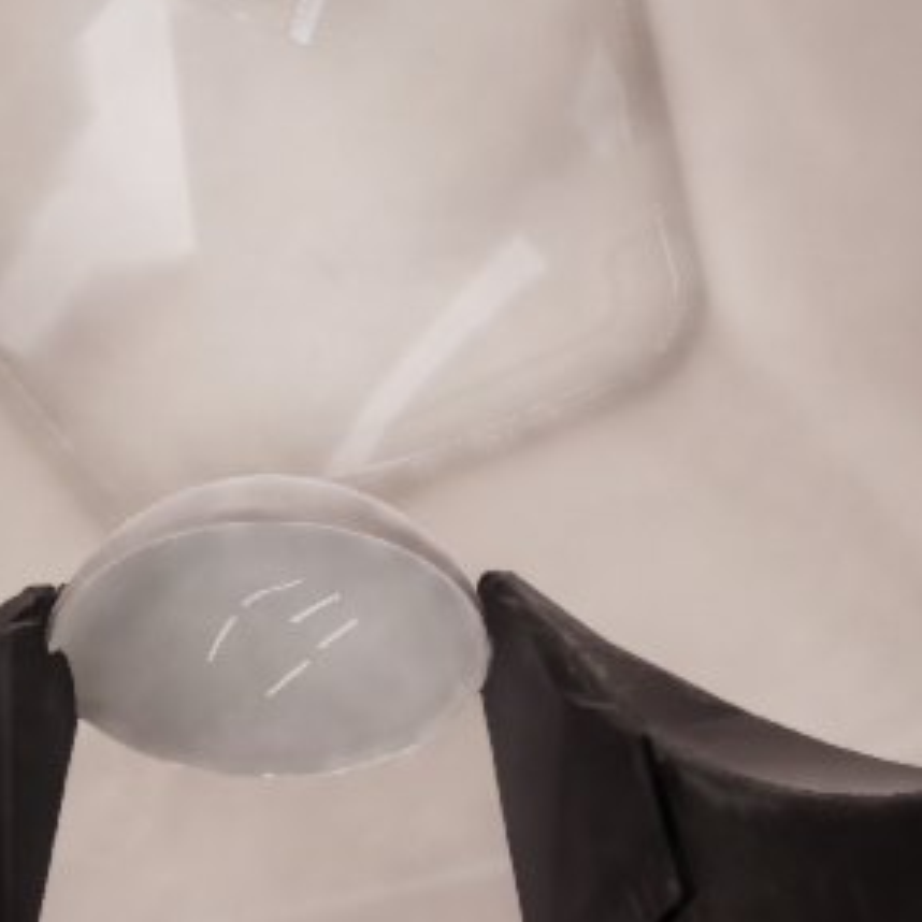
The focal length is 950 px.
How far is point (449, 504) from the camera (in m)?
0.271
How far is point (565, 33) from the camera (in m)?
0.211
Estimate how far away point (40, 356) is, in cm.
26.3
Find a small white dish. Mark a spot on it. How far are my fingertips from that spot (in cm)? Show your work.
Where the fingertips would meet: at (272, 561), depth ≈ 14.6 cm
Small white dish: at (291, 594), depth ≈ 16.1 cm
Ahead = object depth − fingertip depth = 16.1 − 14.6 = 1.5 cm
Right of the fingertips ≈ 0.2 cm
Down from the fingertips ≈ 0.6 cm
Total distance = √(ahead² + right² + down²) = √(1.5² + 0.2² + 0.6²) = 1.6 cm
